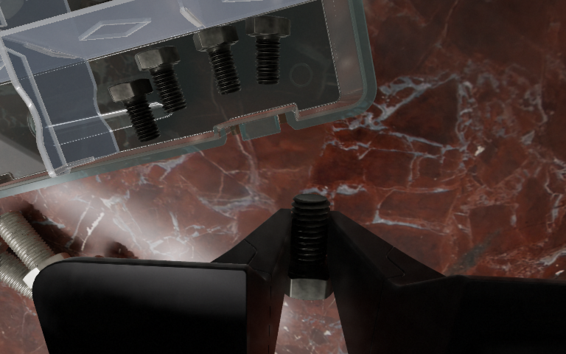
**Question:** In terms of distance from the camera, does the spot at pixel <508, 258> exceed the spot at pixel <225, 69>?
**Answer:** yes

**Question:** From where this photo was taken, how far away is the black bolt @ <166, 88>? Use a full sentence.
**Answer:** In this image, the depth of the black bolt @ <166, 88> is roughly 167 mm.

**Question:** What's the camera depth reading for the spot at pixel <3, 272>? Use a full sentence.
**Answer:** In this image, the depth of the spot at pixel <3, 272> is roughly 193 mm.

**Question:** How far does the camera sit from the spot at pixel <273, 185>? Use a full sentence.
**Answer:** The spot at pixel <273, 185> is at a depth of 194 mm.

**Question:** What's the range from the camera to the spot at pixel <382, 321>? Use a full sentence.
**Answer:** The spot at pixel <382, 321> lies at roughly 63 mm from the camera.

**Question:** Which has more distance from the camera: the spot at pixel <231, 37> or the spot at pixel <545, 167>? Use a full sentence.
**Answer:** Of the two, the spot at pixel <545, 167> and the spot at pixel <231, 37>, the farther is the spot at pixel <545, 167>.

